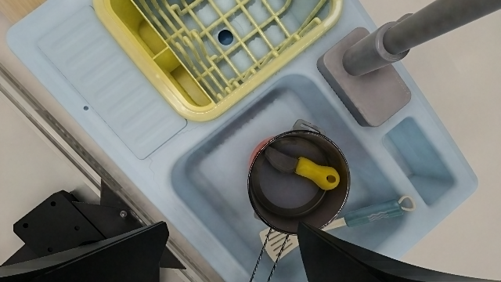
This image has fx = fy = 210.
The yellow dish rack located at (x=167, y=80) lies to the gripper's left.
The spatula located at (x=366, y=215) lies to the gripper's right.
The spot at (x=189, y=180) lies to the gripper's left.
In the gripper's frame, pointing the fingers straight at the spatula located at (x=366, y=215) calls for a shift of 137 mm to the right and 83 mm down.
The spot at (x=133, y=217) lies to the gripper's left.
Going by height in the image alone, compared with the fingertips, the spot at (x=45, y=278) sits lower.
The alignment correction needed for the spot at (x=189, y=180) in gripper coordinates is 62 mm to the left and 64 mm down.
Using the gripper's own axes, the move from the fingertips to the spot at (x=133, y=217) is 138 mm to the left, 115 mm down and 99 mm forward.
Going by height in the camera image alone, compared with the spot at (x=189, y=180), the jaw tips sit lower.
